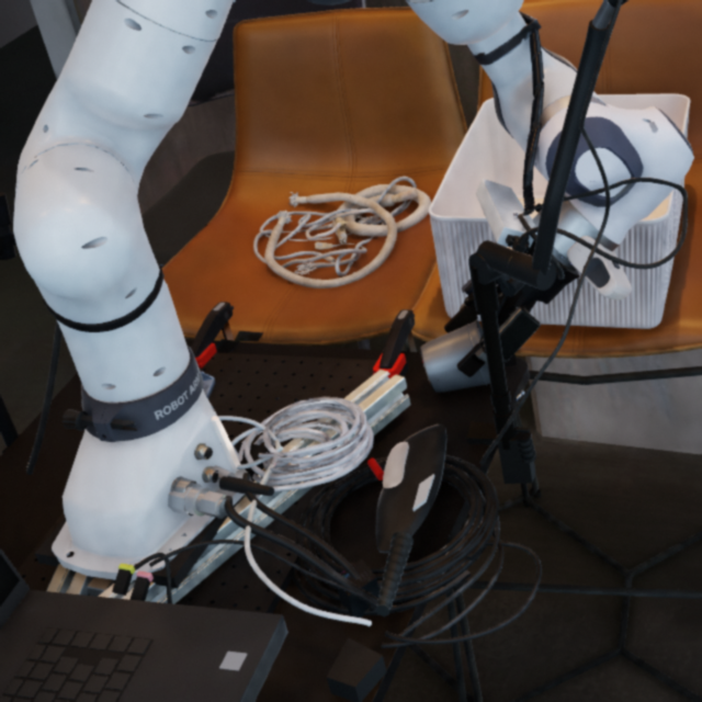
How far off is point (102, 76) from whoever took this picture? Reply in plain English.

I'd say 3.5 feet.

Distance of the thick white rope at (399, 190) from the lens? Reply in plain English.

Maybe 6.5 feet.

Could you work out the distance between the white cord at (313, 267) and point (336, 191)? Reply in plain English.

It comes to 0.7 feet.

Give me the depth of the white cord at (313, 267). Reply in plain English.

Depth: 6.2 feet.

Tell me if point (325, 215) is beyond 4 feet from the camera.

Yes

